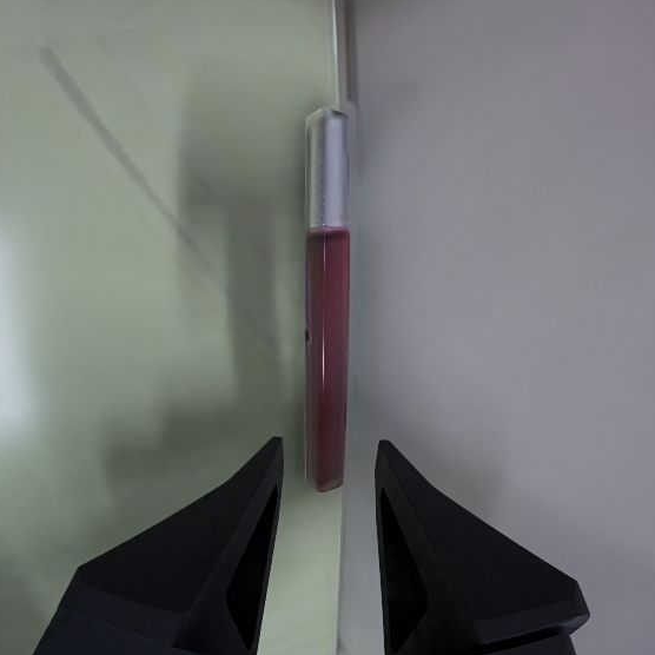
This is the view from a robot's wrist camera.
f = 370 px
Find the real distance, not the image one, between pixel (306, 365) and the lip gloss tube located at (326, 266).
A. 1.9 cm
B. 3.5 cm
C. 12.1 cm
D. 6.5 cm
Answer:
B. 3.5 cm
depth of the lip gloss tube located at (326, 266)
A. 11.4 cm
B. 20.8 cm
Answer:
A. 11.4 cm
Quick one: depth of pixel (422, 563)?
A. 5.5 cm
B. 3.2 cm
Answer:
A. 5.5 cm
Can you estimate how far pixel (432, 628) is from pixel (329, 116)?
A. 4.6 cm
B. 2.7 cm
C. 7.8 cm
D. 13.4 cm
Answer:
D. 13.4 cm
Checking: how far is pixel (410, 485) from pixel (271, 509)?
A. 4.2 cm
B. 10.2 cm
C. 6.5 cm
Answer:
A. 4.2 cm
Can you measure pixel (422, 563) to pixel (259, 556)?
A. 4.8 cm
B. 9.2 cm
Answer:
A. 4.8 cm
Which is the more faraway one, pixel (329, 116) or pixel (259, 556)?
A. pixel (329, 116)
B. pixel (259, 556)
Answer:
A. pixel (329, 116)
From the camera, how far is pixel (410, 485)?
A. 4.6 cm
B. 7.5 cm
C. 2.8 cm
Answer:
B. 7.5 cm
